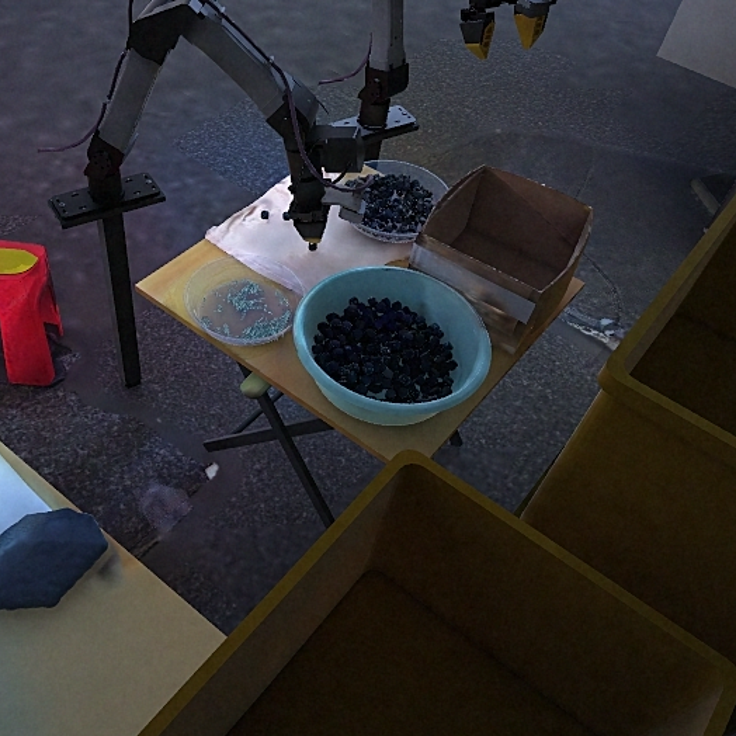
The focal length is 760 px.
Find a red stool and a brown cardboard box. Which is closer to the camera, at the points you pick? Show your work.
Red stool: at (21, 291), depth ~ 171.4 cm
Brown cardboard box: at (495, 263), depth ~ 145.5 cm
Compare the depths: 145.5 < 171.4
Closer to the camera: brown cardboard box
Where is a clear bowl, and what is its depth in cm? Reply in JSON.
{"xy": [273, 276], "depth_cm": 136.6}
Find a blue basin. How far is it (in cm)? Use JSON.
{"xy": [472, 329], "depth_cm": 123.3}
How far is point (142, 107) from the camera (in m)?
1.286
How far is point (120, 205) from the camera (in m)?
1.459
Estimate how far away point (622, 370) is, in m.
0.951
